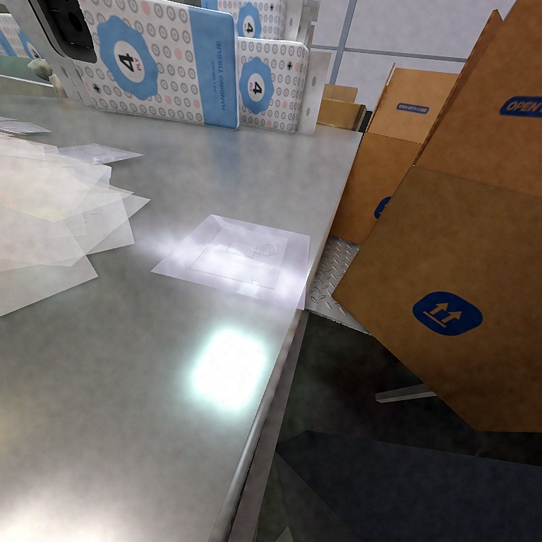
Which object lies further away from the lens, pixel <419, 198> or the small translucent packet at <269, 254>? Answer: pixel <419, 198>
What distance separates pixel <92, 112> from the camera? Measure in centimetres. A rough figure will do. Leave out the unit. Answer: 34
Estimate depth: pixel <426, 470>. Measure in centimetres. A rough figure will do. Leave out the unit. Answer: 17
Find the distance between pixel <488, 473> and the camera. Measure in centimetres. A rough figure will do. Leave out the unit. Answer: 14
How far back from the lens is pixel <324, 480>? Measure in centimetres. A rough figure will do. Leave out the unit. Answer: 24
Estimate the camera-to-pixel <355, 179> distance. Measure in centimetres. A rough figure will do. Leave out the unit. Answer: 54
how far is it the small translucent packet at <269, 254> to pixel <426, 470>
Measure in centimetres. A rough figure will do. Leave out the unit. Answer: 30
